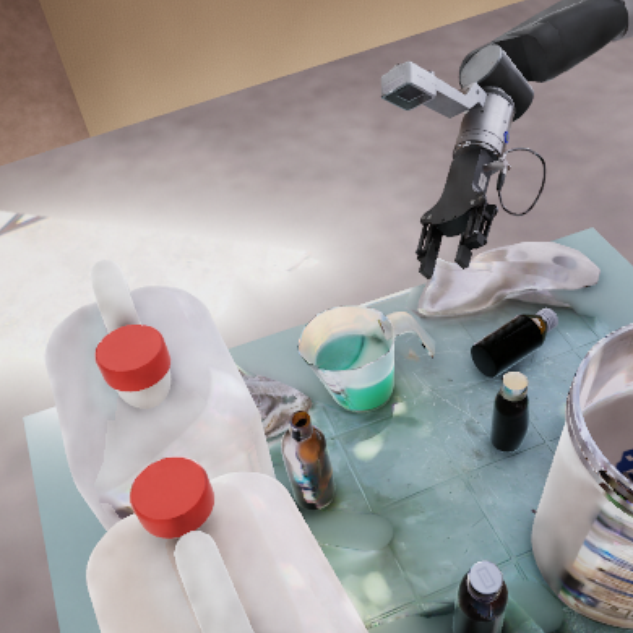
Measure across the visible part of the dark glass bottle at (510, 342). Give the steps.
True size ≈ 10.6 cm
Edges: (475, 366), (545, 320)
Apparent size = sqrt((545 - 475)^2 + (366 - 320)^2) = 84 px
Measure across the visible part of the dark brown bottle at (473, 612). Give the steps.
True size ≈ 4.3 cm
Edges: (454, 608), (503, 619)
Apparent size = sqrt((503 - 454)^2 + (619 - 608)^2) = 50 px
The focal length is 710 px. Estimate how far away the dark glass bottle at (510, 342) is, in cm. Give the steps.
Depth = focal length * true size / apparent size = 710 * 10.6 / 84 = 89.6 cm
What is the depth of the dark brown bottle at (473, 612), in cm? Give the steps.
Depth = focal length * true size / apparent size = 710 * 4.3 / 50 = 61.1 cm
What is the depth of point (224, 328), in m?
1.979
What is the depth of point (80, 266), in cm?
215.2
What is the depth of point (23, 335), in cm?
197.4
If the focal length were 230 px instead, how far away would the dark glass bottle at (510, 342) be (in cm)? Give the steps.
Depth = focal length * true size / apparent size = 230 * 10.6 / 84 = 29.0 cm
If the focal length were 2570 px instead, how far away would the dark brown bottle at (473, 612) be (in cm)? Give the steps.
Depth = focal length * true size / apparent size = 2570 * 4.3 / 50 = 221.0 cm
